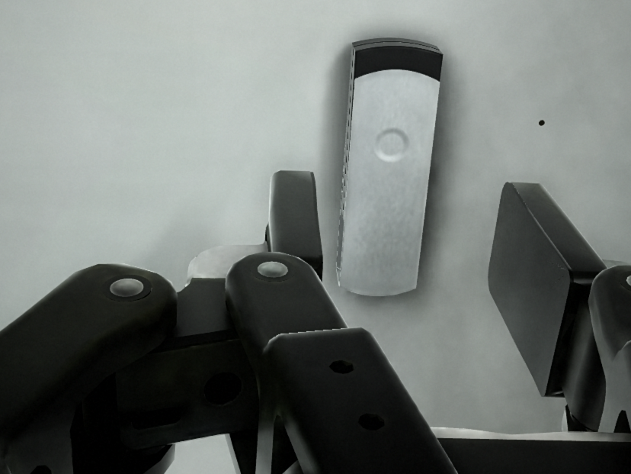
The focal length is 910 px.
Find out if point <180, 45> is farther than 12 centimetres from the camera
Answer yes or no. Yes.
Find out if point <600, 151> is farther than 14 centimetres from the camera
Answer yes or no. Yes.
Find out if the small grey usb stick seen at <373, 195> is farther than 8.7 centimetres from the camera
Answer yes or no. Yes.
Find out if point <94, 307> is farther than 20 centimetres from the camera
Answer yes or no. No.
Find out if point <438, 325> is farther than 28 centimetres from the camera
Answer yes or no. No.
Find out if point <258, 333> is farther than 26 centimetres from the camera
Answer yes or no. No.
